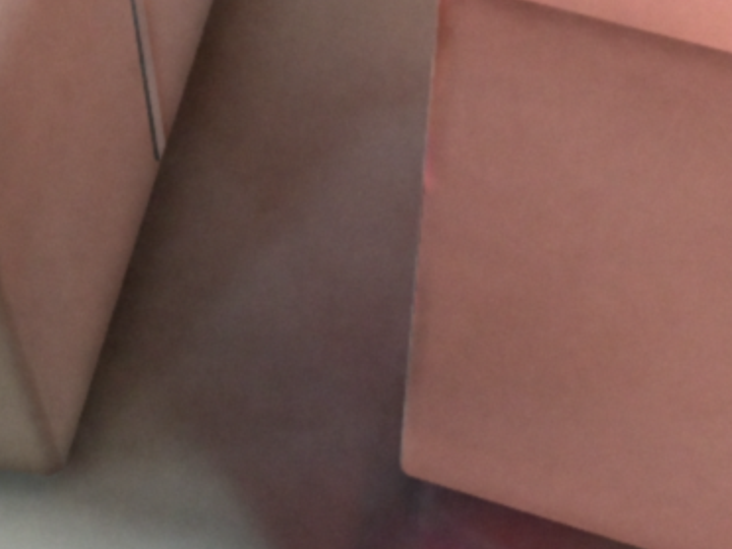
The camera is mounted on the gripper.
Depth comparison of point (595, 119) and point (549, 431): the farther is point (549, 431).
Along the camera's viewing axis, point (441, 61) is 4.8 in out.
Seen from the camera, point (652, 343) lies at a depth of 5.7 in.
